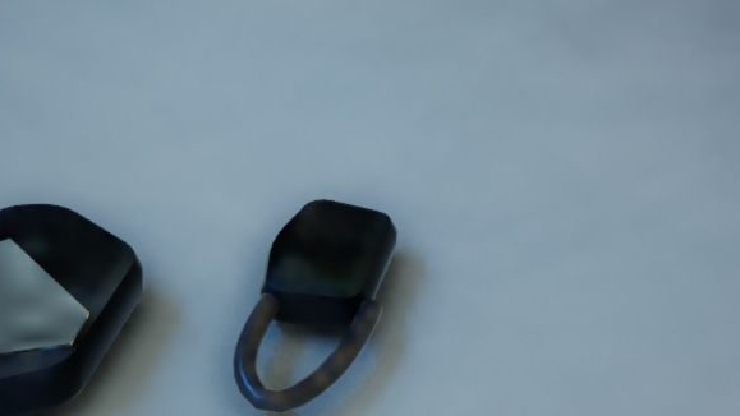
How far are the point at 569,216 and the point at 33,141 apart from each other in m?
0.110

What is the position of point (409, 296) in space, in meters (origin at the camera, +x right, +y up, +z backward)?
(0.007, -0.017, -0.362)

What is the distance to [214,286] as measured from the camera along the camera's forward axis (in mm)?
364

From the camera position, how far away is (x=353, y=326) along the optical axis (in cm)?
34.4

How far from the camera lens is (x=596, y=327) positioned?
355 millimetres

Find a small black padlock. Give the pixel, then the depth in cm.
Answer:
(343, 254), 35.5 cm

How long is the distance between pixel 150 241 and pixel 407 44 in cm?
8.2

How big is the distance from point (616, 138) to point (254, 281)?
0.276 feet

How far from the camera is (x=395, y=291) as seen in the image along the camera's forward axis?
363 mm

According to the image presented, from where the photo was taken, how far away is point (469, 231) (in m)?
0.376

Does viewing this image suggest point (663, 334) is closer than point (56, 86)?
Yes

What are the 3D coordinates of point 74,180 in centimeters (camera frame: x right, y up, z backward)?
(-5.9, 0.5, -38.8)

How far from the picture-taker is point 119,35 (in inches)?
16.80

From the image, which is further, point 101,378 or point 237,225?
point 237,225

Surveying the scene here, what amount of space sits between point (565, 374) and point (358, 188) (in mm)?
64

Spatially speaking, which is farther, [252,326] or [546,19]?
[546,19]

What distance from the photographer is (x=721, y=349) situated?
35.1cm

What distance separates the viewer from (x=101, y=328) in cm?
34.0
